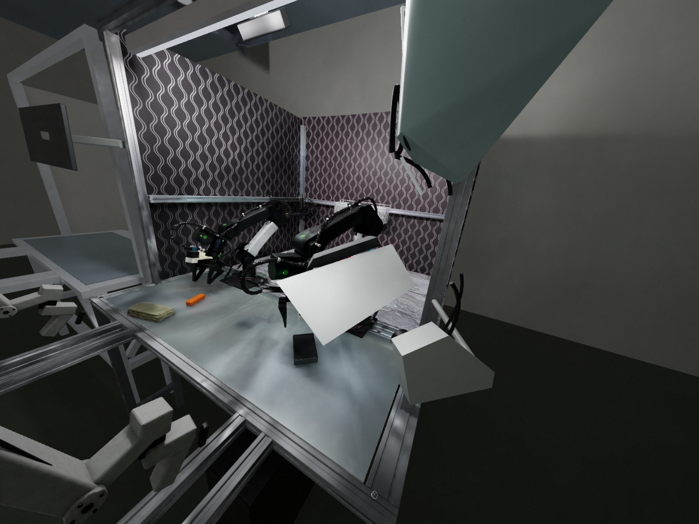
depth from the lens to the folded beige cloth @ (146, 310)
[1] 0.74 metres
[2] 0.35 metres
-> [1]
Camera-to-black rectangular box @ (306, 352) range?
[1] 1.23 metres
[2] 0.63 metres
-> [2]
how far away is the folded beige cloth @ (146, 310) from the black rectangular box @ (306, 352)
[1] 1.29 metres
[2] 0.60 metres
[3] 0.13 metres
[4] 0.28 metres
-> [2]
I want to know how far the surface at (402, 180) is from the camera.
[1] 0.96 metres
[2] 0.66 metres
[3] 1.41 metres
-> [3]
